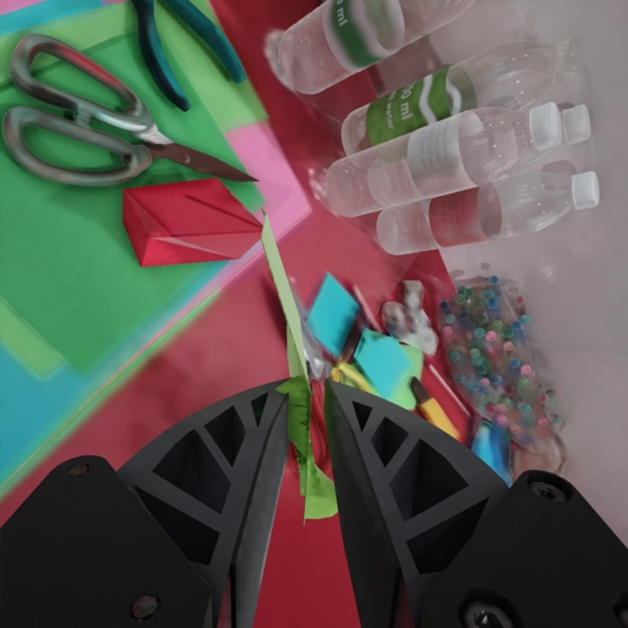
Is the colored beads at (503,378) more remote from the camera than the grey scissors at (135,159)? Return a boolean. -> true
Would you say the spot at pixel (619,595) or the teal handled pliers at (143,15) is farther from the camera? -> teal handled pliers at (143,15)
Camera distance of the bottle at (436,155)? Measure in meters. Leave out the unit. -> 0.366
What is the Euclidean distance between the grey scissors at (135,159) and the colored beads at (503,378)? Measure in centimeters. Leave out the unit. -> 57.6
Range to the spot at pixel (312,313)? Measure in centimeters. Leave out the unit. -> 43.8
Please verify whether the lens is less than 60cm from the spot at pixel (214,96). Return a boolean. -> true
